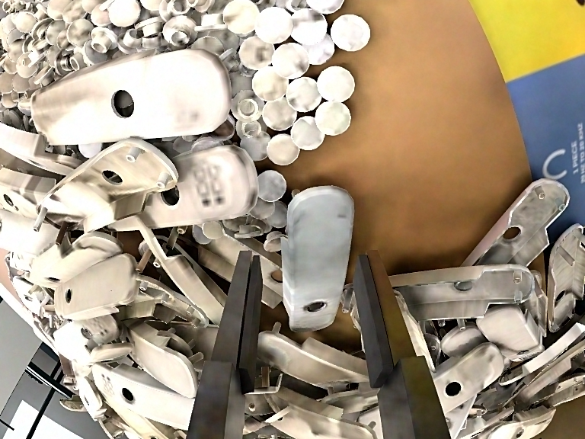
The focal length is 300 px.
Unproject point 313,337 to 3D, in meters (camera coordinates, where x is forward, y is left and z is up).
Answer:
(0.180, -0.013, -0.075)

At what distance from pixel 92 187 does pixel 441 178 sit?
0.447 feet

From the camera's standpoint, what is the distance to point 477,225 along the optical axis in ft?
0.363

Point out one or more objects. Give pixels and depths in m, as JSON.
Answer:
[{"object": "off-white plastic casing", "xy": [77, 205], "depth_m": 0.111}, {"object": "white elongated plastic casing", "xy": [315, 280], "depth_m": 0.120}]

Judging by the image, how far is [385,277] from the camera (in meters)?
0.089

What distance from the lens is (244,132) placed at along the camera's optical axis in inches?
3.80

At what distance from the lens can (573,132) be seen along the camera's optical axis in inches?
3.14

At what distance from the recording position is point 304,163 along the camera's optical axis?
10.9 centimetres

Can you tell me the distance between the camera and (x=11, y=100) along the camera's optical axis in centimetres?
8.9

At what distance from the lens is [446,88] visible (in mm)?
82

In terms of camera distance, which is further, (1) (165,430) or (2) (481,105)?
(1) (165,430)

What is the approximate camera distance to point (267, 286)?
153 millimetres

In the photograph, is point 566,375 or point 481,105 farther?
point 566,375

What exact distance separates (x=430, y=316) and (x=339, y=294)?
46mm

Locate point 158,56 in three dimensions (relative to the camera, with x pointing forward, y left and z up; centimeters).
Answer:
(6.5, 3.5, 4.2)

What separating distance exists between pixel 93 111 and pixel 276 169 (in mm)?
69

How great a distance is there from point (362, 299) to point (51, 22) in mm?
153

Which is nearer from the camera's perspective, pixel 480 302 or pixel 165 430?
pixel 480 302
